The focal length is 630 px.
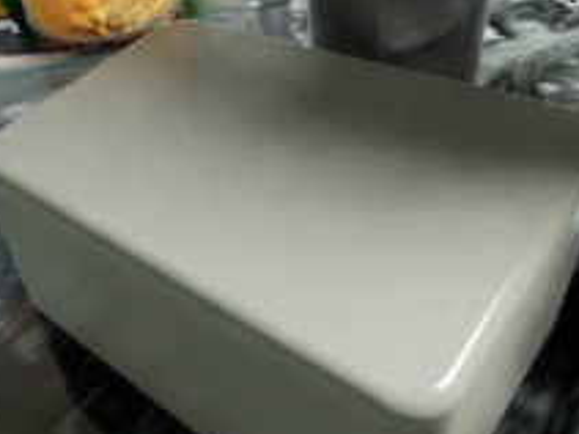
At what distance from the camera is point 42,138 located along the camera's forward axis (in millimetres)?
128

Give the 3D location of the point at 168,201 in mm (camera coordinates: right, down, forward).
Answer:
(-23, -3, 113)

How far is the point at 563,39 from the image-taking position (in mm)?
229

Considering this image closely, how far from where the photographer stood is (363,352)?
9.1 centimetres

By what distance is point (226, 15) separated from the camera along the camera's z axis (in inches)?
10.93

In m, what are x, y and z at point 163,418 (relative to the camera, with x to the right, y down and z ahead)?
(-0.029, 0.043, 0.138)

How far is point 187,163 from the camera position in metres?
0.12

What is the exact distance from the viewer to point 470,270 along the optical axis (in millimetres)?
102

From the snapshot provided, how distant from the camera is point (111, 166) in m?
0.12

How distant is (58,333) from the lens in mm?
152

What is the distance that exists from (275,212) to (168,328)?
0.03 metres
